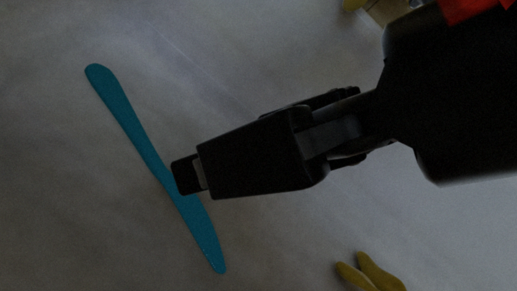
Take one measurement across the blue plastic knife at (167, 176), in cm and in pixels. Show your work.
Real span ~ 16.8 cm
Edges: (93, 63), (224, 262)
Span in pixels = sqrt((224 - 93)**2 + (262 - 63)**2) = 238 px
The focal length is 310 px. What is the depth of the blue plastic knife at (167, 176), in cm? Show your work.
Distance from the camera = focal length * real span / span in pixels = 310 * 16.8 / 238 = 21.9 cm
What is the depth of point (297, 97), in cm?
32.7
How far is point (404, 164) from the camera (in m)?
0.348
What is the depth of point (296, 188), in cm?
10.1
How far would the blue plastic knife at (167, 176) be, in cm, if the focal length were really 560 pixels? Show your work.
Distance from the camera = focal length * real span / span in pixels = 560 * 16.8 / 238 = 39.5 cm
